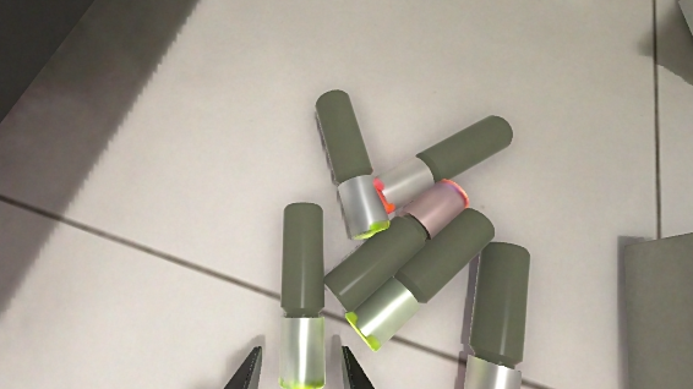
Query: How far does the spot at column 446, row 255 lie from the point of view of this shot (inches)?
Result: 5.2
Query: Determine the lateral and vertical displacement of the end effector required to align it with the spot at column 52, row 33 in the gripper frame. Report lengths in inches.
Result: 3.7 to the left, then 4.8 up
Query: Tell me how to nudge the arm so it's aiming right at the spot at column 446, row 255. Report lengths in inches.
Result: 2.5 to the right, then 1.3 up
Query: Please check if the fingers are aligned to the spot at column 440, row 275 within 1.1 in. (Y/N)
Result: N
